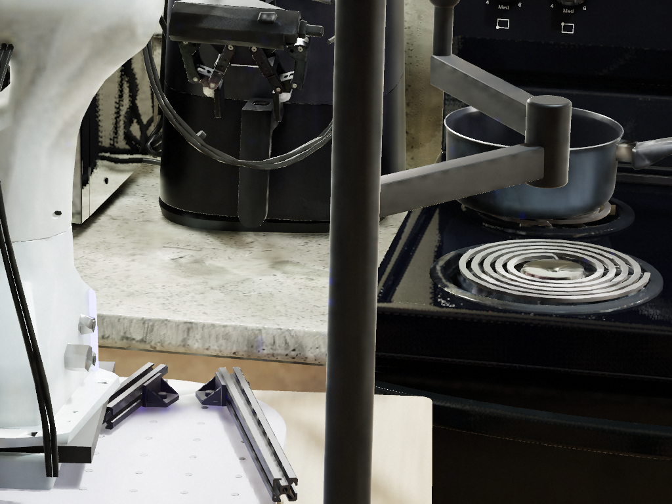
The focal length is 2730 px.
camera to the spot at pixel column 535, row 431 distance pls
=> Approximately 2.55 m.
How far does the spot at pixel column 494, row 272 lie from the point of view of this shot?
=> Approximately 2.82 m.
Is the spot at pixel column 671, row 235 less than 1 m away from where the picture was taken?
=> No.
